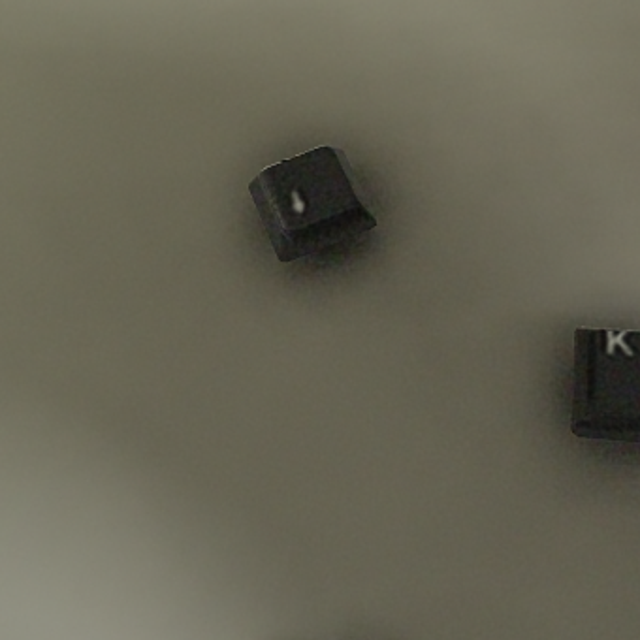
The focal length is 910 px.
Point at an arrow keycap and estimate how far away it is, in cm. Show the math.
Location: (309, 208)
Opposite edges: (261, 220), (357, 182)
Apparent size = sqrt((357 - 261)**2 + (220 - 182)**2) = 103 px
Real size ~ 1.8 cm
Depth = focal length * real size / apparent size = 910 * 1.8 / 103 = 15.9 cm
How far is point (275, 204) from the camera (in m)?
0.151
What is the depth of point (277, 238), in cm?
15.1
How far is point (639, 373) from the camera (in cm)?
13.2
